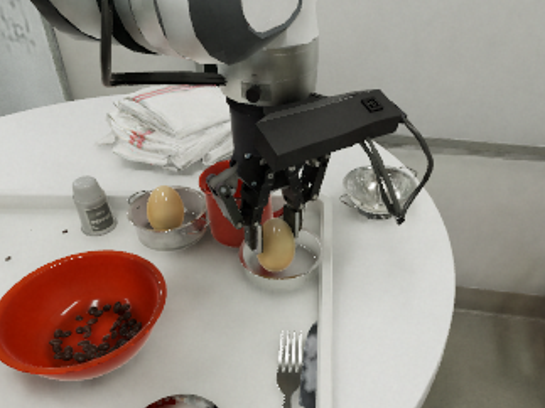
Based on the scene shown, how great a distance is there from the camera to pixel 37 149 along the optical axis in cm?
90.4

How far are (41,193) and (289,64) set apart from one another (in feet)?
1.496

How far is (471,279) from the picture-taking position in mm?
1416

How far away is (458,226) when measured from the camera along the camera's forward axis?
1.329 metres

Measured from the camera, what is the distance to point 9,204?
744 millimetres

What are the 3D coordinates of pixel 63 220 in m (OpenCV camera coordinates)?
(-0.277, 0.026, 0.725)

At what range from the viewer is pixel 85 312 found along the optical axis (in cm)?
57.3

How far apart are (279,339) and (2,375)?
0.895 ft

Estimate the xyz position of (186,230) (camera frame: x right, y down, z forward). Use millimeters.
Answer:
(-101, 36, 642)

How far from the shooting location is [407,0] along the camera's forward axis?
3.464ft

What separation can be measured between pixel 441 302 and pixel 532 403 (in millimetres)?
895

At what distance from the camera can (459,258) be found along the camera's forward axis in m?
1.386

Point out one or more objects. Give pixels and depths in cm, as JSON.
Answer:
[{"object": "folded white towels", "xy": [127, 135], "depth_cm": 82.4}, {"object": "red bowl", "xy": [16, 331], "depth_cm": 52.0}]

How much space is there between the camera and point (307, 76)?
1.470 feet

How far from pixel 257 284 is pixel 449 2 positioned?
2.502 feet
